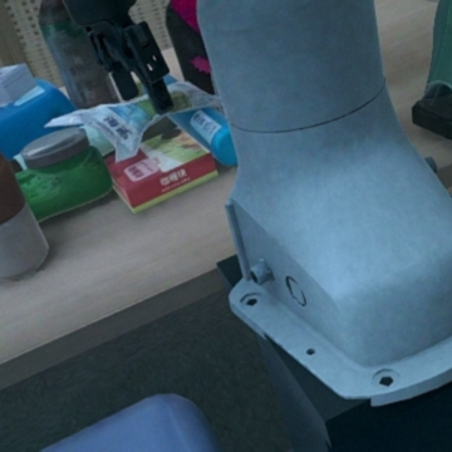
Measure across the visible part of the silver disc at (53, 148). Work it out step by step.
Real span ~ 6.9 cm
Edges: (24, 160), (86, 135)
Span in the image = sqrt((86 - 24)**2 + (160 - 135)**2) = 67 px
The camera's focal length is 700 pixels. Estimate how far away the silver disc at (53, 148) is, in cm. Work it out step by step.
Depth = focal length * real span / span in the image = 700 * 6.9 / 67 = 72.1 cm
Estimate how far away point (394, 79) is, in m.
0.870
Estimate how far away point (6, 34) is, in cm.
178.5
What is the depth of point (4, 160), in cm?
64.3
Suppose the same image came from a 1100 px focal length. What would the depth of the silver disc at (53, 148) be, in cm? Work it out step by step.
Depth = focal length * real span / span in the image = 1100 * 6.9 / 67 = 113.3 cm
